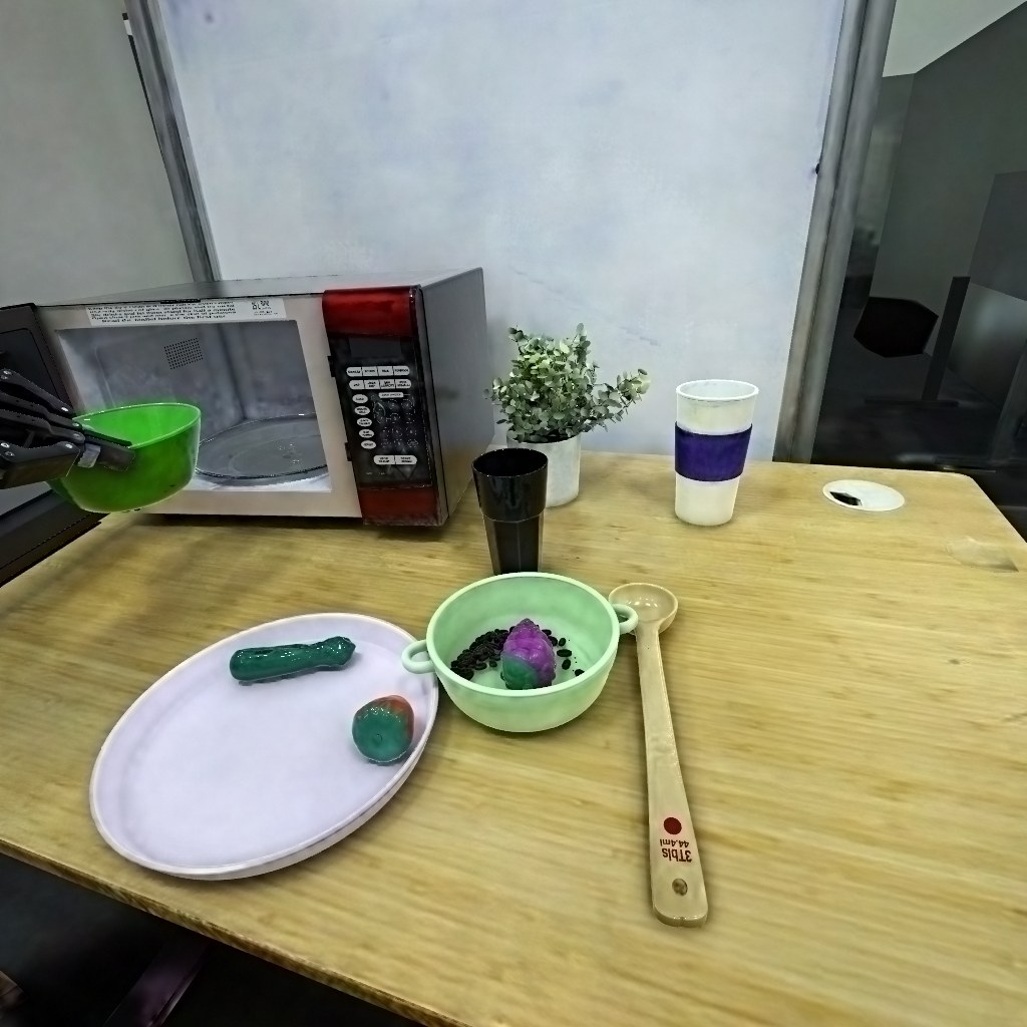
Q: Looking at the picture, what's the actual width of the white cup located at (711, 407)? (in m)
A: 0.080 m
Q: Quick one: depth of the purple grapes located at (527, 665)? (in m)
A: 0.450 m
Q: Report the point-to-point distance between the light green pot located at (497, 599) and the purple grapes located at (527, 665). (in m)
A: 0.102 m
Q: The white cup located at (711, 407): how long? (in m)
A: 0.174 m
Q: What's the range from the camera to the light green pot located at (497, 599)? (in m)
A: 0.541 m
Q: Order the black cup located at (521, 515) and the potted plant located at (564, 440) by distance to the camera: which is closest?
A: The black cup
